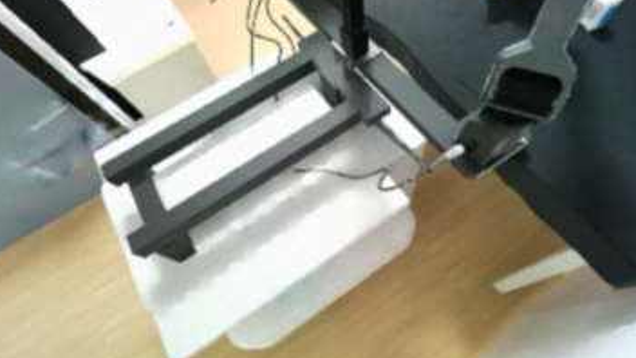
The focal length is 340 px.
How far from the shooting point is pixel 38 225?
156.1 cm

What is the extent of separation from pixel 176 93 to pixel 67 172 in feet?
1.773

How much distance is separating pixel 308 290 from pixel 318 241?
0.425m

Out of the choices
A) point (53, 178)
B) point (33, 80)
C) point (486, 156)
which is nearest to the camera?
point (486, 156)

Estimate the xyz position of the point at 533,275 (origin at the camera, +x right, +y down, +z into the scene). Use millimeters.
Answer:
(593, 265, 889)

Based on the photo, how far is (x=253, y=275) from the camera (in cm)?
68.4

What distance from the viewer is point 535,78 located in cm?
42.6

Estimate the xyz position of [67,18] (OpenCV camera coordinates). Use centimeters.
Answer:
(-86.5, -55.5, 121.6)

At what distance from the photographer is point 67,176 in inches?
56.95

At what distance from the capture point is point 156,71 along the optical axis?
1.377 meters

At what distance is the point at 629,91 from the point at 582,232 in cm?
30.0

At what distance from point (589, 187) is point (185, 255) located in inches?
30.08

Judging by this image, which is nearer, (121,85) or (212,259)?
(212,259)

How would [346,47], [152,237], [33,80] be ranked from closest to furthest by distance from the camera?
[152,237] → [346,47] → [33,80]

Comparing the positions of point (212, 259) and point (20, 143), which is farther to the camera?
point (20, 143)

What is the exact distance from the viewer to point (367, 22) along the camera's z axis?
81.1 cm

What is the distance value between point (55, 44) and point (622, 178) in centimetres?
168.7

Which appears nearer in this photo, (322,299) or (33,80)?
(322,299)

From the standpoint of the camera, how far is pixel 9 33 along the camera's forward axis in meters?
0.985

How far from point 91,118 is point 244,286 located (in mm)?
1035

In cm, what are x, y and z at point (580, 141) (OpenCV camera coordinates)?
(47.5, -6.6, 58.0)

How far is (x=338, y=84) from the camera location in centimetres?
69.7

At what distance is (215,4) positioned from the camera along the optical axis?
208.2cm
